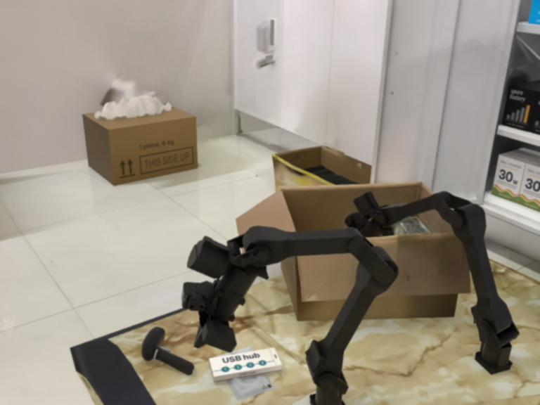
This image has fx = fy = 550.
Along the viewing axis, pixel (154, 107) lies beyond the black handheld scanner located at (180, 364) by 1.29 meters.
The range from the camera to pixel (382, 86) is 1.77 meters.
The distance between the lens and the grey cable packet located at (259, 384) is 1.28 meters.
